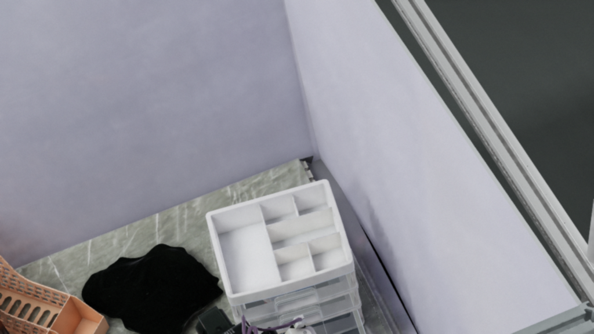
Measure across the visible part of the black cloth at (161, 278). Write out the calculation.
Real span ≈ 18.6 cm
Endpoints: (121, 318), (188, 253)
Span in the image = √((188 − 121)² + (318 − 253)²) = 93 px
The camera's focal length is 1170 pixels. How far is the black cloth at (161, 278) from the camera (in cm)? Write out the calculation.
Depth = focal length × real span / span in the image = 1170 × 18.6 / 93 = 234.0 cm
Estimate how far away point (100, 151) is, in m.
2.286
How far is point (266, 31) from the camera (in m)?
2.209
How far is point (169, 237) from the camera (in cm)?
243.9
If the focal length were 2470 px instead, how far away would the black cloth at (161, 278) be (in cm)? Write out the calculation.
Depth = focal length × real span / span in the image = 2470 × 18.6 / 93 = 494.0 cm
